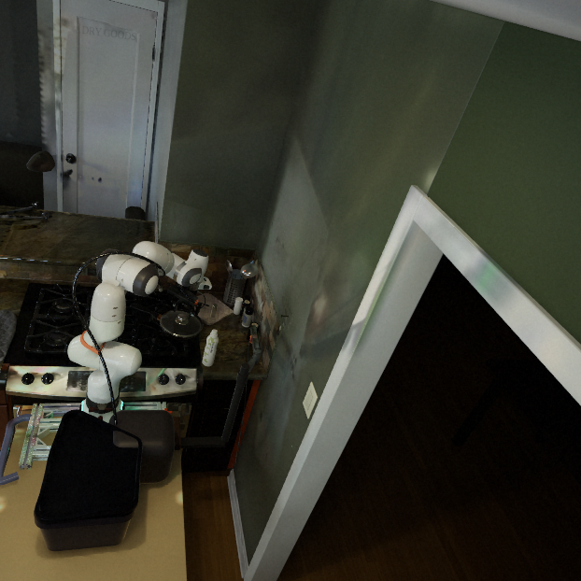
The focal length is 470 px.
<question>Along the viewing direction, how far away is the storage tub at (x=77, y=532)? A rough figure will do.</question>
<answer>1.4 m</answer>
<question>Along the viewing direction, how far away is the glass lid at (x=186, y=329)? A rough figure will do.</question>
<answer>2.2 m</answer>
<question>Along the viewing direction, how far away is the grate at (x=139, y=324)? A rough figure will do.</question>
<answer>2.2 m</answer>
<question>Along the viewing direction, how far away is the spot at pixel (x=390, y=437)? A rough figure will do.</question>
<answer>3.3 m</answer>
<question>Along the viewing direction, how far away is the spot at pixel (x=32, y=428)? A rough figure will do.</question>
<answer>1.8 m</answer>
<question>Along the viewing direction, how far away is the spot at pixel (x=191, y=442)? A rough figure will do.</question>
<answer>1.9 m</answer>
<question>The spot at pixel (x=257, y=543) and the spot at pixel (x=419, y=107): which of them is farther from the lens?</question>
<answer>the spot at pixel (x=257, y=543)</answer>
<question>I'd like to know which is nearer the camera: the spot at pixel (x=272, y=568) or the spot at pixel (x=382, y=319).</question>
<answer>the spot at pixel (x=382, y=319)</answer>
